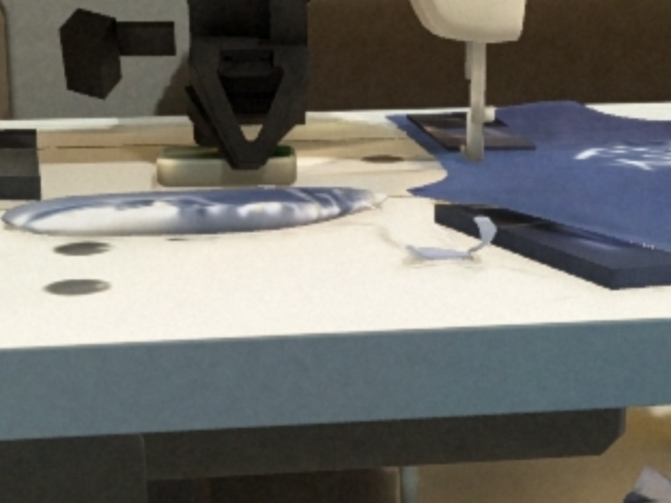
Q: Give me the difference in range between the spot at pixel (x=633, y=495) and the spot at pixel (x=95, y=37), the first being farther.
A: 1.434 m
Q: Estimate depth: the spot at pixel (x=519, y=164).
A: 0.857 m
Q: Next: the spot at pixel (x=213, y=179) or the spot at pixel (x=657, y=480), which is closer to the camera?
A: The spot at pixel (x=213, y=179)
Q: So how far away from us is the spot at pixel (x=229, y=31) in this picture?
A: 0.843 m
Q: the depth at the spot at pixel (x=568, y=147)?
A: 0.911 m
